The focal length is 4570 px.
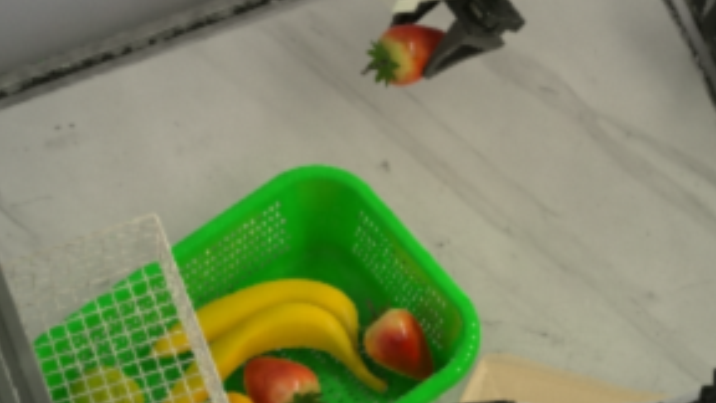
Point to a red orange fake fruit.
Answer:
[401, 68]

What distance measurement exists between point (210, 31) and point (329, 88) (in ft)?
0.499

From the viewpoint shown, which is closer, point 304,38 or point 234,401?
point 234,401

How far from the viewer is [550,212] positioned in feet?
13.748

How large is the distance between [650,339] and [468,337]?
0.646ft

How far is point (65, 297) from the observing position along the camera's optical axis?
164.62 inches

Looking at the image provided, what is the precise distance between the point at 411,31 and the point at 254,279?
0.267 metres

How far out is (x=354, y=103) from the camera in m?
4.265

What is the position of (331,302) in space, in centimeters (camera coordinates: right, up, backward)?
(-2.3, -9.1, -411.2)

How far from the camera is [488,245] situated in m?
4.178

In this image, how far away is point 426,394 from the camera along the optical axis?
3987 millimetres

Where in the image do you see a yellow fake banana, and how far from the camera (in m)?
[247,322], 4.104 m

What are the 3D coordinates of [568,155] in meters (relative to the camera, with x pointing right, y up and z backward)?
(0.194, 0.042, -4.220)

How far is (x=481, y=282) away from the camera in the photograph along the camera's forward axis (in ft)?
13.643

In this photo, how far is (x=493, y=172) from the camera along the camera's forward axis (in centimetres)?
421.6

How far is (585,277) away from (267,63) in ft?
1.247

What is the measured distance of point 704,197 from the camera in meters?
4.187
